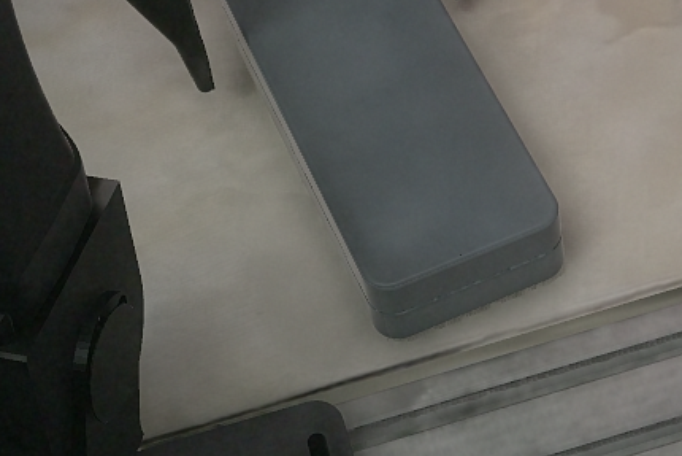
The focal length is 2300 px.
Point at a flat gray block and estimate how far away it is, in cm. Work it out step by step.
Position in the image: (332, 42)
Opposite edges: (295, 164), (482, 73)
Apparent span = √((482 − 295)² + (164 − 73)²) = 208 px
Actual span ≈ 7.1 cm
Depth = focal length × actual span / apparent span = 2300 × 7.1 / 208 = 78.5 cm
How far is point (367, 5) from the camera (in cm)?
80.8
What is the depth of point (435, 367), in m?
0.753
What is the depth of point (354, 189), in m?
0.756
